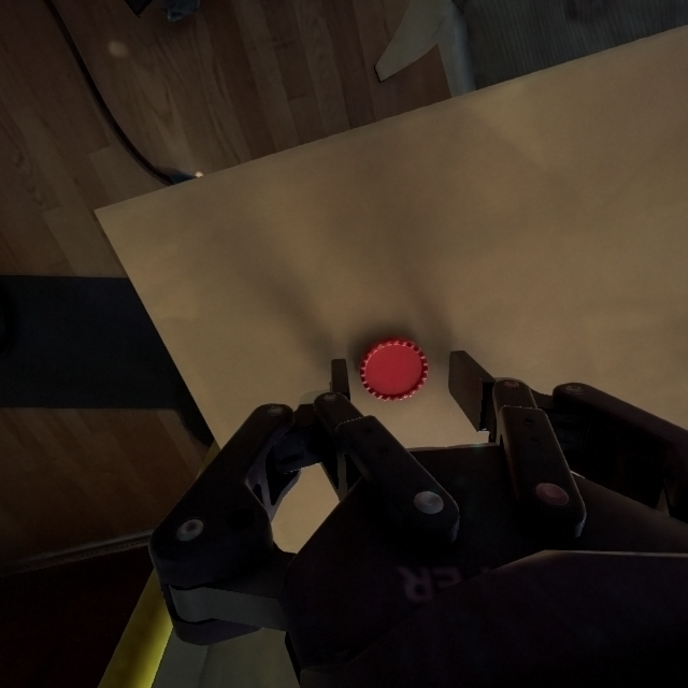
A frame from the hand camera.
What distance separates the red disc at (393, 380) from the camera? 17.1 cm
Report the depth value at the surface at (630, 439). 9.9 cm
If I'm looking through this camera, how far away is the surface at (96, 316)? 92.6 cm
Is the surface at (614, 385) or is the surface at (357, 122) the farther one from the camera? The surface at (357, 122)
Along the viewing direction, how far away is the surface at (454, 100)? 12.9 cm
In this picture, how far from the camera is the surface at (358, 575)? 6.3 cm
